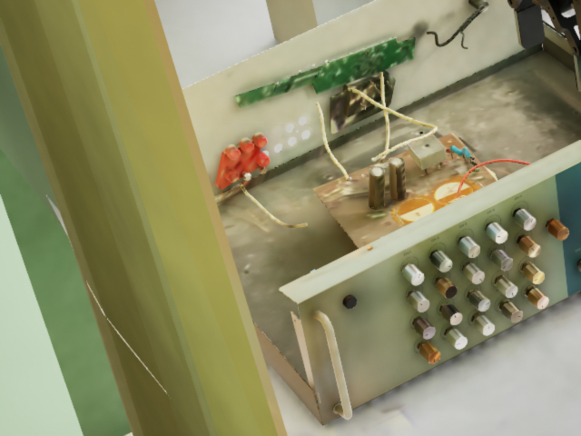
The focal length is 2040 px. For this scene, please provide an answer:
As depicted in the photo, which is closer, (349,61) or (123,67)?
(123,67)

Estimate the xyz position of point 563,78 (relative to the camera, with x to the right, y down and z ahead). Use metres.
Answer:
(0.293, -0.150, 2.194)

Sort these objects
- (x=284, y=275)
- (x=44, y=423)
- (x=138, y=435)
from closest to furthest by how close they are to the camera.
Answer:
(x=44, y=423) → (x=284, y=275) → (x=138, y=435)

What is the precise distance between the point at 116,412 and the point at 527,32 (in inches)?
53.73

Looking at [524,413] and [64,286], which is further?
[64,286]

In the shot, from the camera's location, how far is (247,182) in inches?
84.53

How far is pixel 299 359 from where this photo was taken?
6.292ft

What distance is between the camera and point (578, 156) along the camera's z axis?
183.1 cm

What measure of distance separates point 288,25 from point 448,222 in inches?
23.45

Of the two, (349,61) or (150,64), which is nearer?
(150,64)

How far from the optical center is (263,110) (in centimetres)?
211.5

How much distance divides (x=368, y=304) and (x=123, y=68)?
493mm

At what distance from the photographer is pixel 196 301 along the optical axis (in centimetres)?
148.5

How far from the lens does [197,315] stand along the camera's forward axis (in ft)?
4.920

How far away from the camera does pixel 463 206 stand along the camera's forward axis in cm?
180.9

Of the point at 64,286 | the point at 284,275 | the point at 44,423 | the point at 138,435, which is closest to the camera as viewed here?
the point at 44,423

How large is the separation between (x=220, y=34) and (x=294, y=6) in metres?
0.178

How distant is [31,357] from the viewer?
0.999 metres

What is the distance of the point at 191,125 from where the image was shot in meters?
1.357

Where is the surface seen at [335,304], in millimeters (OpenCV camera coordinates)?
(39, 75, 1771)

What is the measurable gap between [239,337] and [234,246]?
619mm

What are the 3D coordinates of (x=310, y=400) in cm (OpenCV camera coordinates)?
(1.8, 16.4, 183.9)

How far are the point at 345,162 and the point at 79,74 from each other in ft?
1.920
